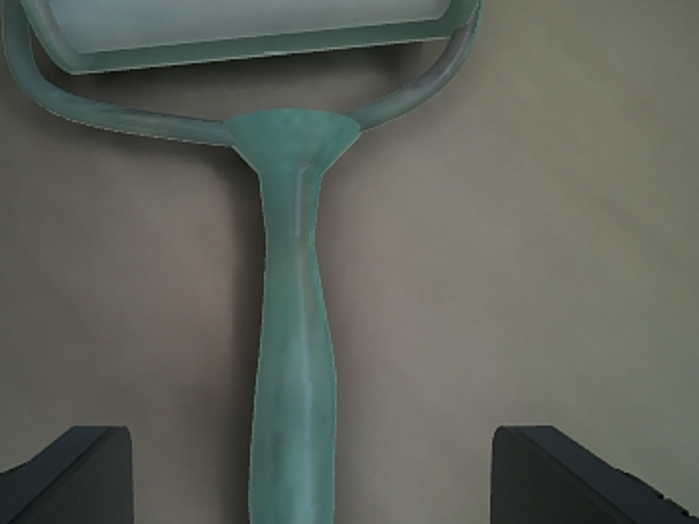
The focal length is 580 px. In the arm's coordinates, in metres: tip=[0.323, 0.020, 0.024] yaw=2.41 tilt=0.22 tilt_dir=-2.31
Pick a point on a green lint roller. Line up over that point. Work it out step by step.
Green lint roller: pixel (300, 507)
Where the gripper would land: (305, 453)
Error right in the picture ~ -0.001 m
Error up in the picture ~ -0.012 m
Picture right, in the arm's axes = (cos(yaw), sin(yaw)) = (cos(2.41), sin(2.41)) = (-0.744, 0.668)
Picture up, in the arm's axes = (-sin(yaw), cos(yaw)) = (-0.668, -0.744)
Move = error right * picture right + error up * picture up = -0.001 * (-0.744, 0.668) + (-0.012) * (-0.668, -0.744) = (0.009, 0.008) m
Target = tip + move = (0.323, 0.020) + (0.009, 0.008) = (0.332, 0.028) m
Length of the move = sqrt(0.009**2 + 0.008**2) = 0.012 m
Lined up before moving (within 0.02 m)? 0.012 < 0.02, so yes
